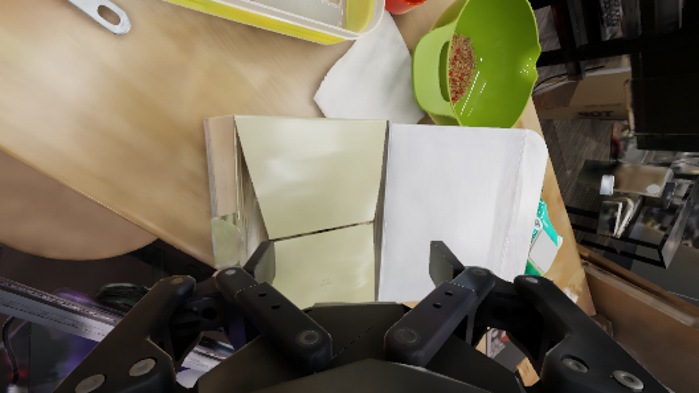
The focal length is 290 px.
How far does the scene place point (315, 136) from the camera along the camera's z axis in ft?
0.63

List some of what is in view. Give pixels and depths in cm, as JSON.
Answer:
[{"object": "green bowl", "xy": [486, 99], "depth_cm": 46.9}]

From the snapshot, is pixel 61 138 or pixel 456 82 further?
pixel 456 82

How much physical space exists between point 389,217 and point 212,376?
18.4 cm

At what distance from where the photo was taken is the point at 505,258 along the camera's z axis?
26.5cm

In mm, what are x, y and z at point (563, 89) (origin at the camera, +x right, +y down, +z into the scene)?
(1181, -590, 1667)

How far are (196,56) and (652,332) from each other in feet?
4.85

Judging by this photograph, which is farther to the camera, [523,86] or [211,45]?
[523,86]

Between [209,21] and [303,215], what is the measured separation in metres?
0.22

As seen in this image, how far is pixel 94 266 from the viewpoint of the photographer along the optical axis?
3.417 ft

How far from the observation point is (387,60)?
1.282 ft

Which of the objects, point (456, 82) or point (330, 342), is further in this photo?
point (456, 82)

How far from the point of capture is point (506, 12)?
40.8cm

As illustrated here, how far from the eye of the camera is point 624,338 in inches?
46.69

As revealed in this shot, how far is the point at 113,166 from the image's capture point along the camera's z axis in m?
0.26

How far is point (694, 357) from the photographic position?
891 mm

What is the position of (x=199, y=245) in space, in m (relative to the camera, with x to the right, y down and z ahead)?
(-0.164, 0.054, 0.314)

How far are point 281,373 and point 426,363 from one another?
0.04 meters
